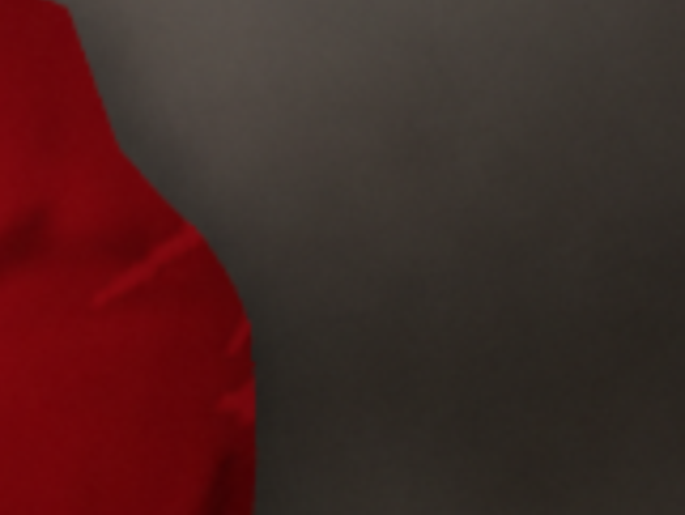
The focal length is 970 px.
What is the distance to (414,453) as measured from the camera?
103mm

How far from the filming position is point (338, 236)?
100mm

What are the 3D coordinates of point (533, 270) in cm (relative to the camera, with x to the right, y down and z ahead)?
(1.8, 0.2, 10.1)

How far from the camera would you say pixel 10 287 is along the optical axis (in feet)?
0.272

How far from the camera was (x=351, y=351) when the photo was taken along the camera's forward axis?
10.1 cm

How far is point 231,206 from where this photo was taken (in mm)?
99

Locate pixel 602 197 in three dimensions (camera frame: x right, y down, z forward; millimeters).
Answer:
(23, -5, 100)

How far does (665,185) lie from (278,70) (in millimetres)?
37

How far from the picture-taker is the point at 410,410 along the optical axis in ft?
0.336

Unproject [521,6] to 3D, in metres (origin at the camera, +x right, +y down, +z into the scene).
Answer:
(0.015, -0.023, 0.098)

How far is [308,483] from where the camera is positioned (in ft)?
0.337

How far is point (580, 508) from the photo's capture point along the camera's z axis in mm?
104

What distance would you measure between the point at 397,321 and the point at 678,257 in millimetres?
26

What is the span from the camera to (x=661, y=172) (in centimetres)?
10.0
